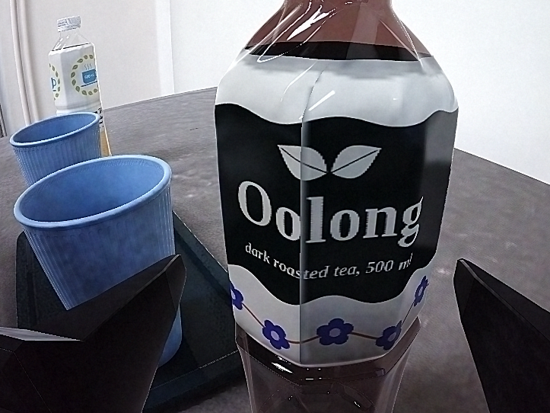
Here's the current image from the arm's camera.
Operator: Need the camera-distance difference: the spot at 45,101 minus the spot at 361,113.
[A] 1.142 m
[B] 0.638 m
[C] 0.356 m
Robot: [A] 1.142 m
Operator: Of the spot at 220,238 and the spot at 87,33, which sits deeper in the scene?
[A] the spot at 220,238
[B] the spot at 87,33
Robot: [B] the spot at 87,33
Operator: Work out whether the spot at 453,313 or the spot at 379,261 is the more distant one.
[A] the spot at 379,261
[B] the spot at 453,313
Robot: [B] the spot at 453,313
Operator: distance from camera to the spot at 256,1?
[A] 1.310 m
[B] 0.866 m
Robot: [B] 0.866 m
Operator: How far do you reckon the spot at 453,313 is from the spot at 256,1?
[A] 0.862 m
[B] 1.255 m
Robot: [A] 0.862 m
